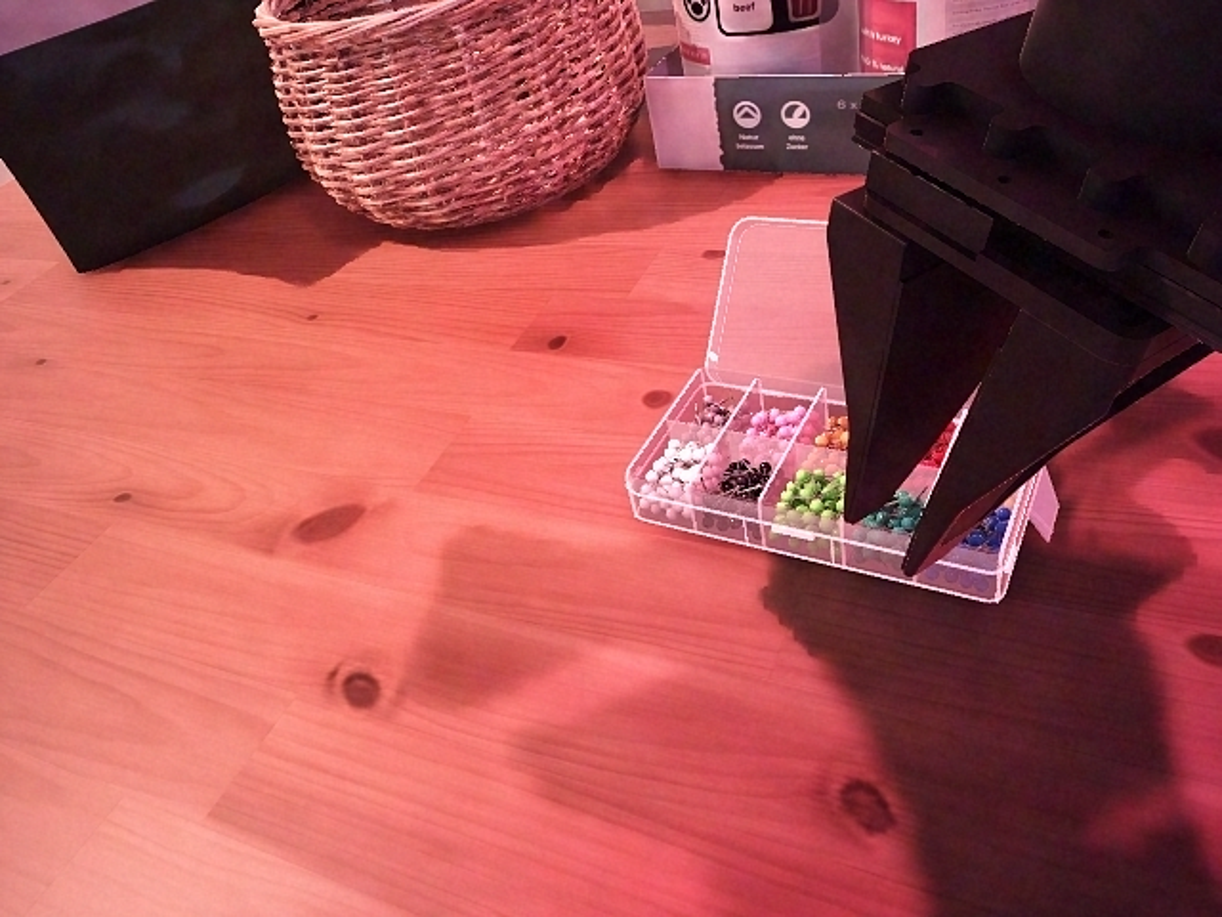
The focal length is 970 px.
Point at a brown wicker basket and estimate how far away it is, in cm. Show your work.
Position in the image: (466, 140)
Edges: (282, 115), (639, 115)
Span in pixels = 639 − 282 = 357 px
Physical span ≈ 19.9 cm
Distance = focal length × physical span ÷ span in pixels = 970 × 19.9 ÷ 357 = 54.1 cm
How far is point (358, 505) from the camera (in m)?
0.38
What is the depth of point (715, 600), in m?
0.31
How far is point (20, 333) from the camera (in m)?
0.56
